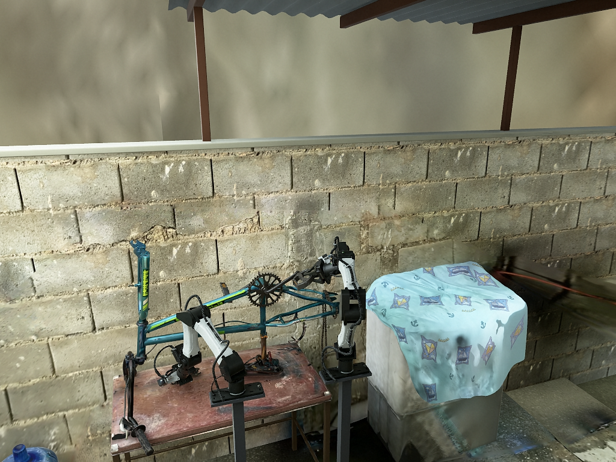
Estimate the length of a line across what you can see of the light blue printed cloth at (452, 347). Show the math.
True size ≈ 76.6 cm
Edges: (440, 265), (460, 398)
Apparent size = √((460 - 440)² + (398 - 265)²) = 134 px
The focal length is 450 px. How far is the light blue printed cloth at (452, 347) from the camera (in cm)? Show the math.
Depth = focal length · true size / apparent size = 450 · 76.6 / 134 = 257.2 cm
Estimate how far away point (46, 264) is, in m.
2.070
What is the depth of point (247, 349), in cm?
254.7
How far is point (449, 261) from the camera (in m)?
2.886
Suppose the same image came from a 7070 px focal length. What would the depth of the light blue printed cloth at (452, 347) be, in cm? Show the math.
Depth = focal length · true size / apparent size = 7070 · 76.6 / 134 = 4041.5 cm
